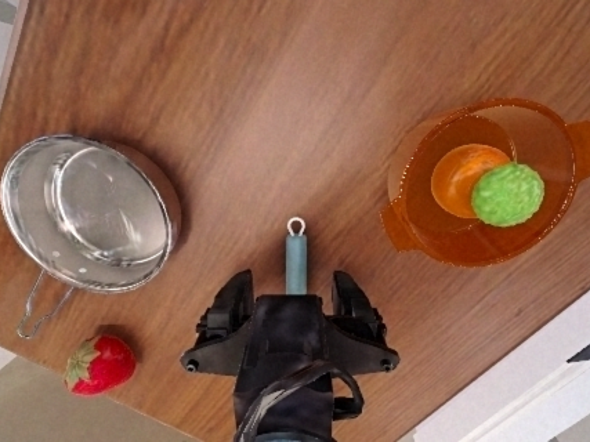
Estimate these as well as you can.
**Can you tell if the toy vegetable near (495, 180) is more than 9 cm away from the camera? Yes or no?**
Yes

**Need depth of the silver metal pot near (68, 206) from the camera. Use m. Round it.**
0.19 m

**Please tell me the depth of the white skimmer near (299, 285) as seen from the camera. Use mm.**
185 mm

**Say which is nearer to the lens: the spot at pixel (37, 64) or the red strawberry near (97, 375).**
The spot at pixel (37, 64)

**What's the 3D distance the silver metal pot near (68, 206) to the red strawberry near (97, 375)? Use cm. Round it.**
12 cm

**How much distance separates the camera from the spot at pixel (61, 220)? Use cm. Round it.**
19 cm

